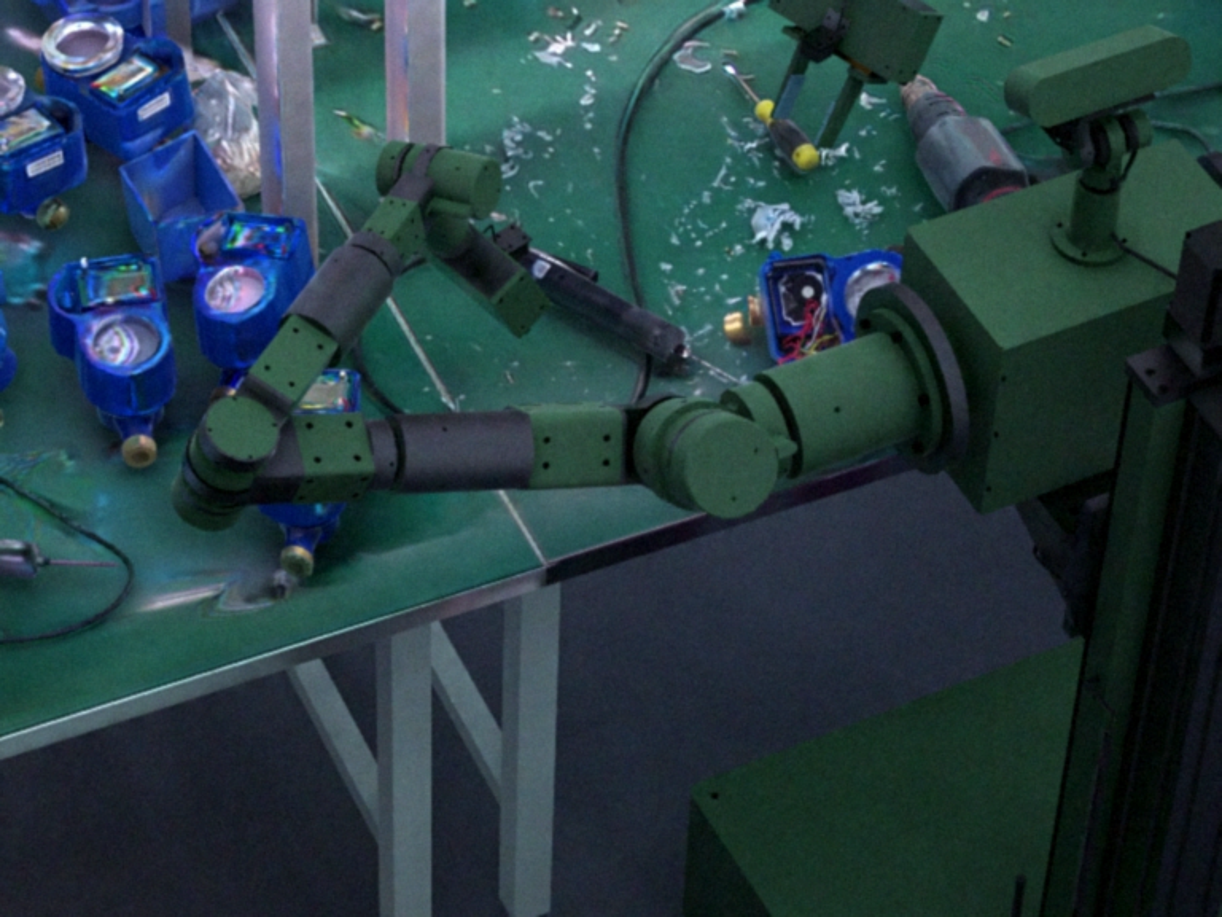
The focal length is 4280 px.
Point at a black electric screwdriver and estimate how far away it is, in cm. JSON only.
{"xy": [664, 336], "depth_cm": 391.1}
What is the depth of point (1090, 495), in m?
3.677
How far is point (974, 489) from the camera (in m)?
3.649
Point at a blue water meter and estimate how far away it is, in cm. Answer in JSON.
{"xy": [126, 311], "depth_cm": 382.1}
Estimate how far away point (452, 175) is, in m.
3.574
